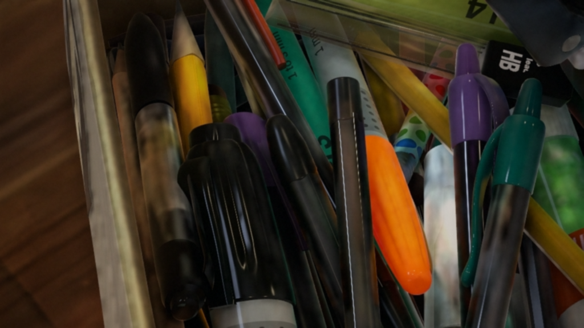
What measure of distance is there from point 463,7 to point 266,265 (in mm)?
107

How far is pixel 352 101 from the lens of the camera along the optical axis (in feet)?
1.573

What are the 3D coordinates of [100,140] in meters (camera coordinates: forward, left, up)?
(0.434, 0.040, 0.005)

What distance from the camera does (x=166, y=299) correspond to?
451 millimetres

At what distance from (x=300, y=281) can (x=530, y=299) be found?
0.180 feet

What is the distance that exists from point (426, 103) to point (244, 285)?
83 mm

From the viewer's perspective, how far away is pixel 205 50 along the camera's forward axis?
1.850 feet

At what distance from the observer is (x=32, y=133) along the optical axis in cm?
57.2

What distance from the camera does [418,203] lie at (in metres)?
0.529

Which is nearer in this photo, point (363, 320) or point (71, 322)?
point (363, 320)

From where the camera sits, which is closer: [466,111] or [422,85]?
[466,111]

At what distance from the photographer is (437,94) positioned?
1.778ft

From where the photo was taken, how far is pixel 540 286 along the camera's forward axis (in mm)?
488

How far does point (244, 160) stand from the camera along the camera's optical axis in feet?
1.583

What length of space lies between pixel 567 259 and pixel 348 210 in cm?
5.1

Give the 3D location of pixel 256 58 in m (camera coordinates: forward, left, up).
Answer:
(0.509, 0.009, 0.026)

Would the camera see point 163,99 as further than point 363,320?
Yes
